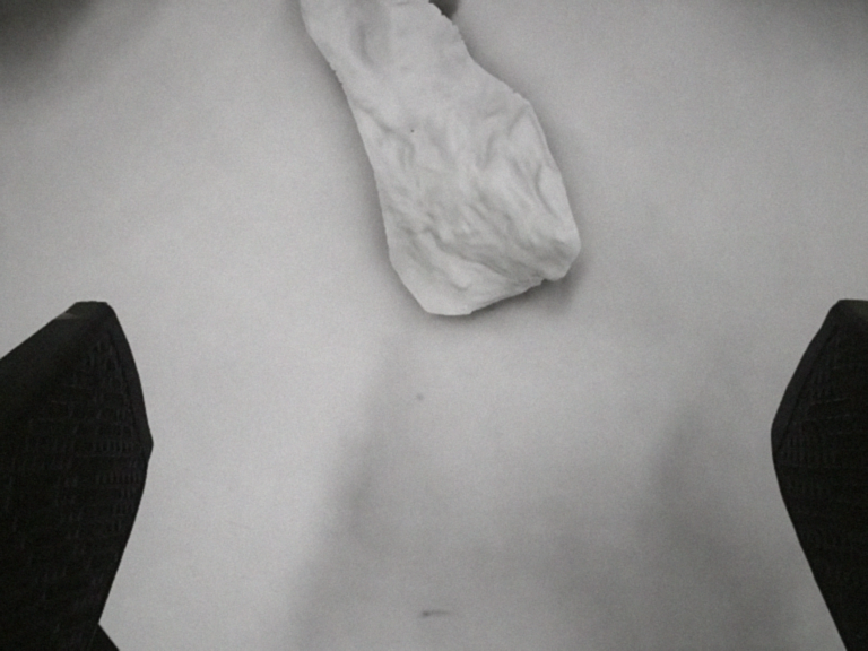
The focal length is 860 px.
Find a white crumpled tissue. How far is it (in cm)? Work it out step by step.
Location: (472, 188)
Edge pixels: (370, 161), (530, 104)
Apparent size = sqrt((530 - 370)^2 + (161 - 104)^2) = 170 px
Physical size ≈ 4.0 cm
Depth = focal length * physical size / apparent size = 860 * 4.0 / 170 = 20.2 cm
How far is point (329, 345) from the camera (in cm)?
21.6
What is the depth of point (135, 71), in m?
0.207
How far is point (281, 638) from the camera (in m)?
0.226
